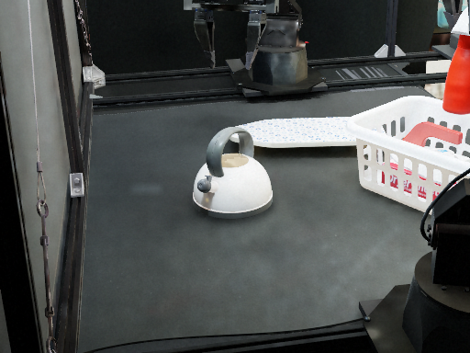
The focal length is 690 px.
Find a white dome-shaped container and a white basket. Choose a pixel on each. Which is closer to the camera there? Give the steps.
White dome-shaped container: at (235, 193), depth ≈ 101.0 cm
White basket: at (393, 110), depth ≈ 112.9 cm
Comparison: 101.0 < 112.9
Closer to the camera: white dome-shaped container
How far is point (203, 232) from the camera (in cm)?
99.1
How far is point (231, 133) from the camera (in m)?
1.012
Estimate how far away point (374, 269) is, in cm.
89.1
